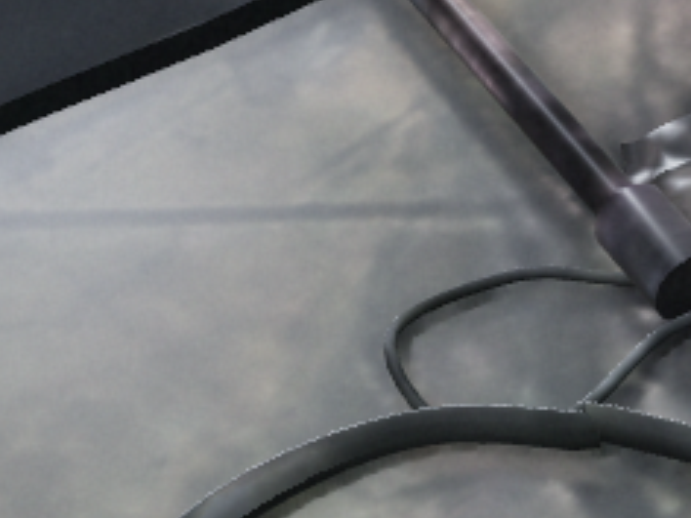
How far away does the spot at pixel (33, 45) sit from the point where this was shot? 943 millimeters.
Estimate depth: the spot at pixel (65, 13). 952 millimeters.
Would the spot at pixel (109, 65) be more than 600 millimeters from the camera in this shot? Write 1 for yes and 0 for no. 1
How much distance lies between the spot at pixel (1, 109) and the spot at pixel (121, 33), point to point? 39 millimeters.
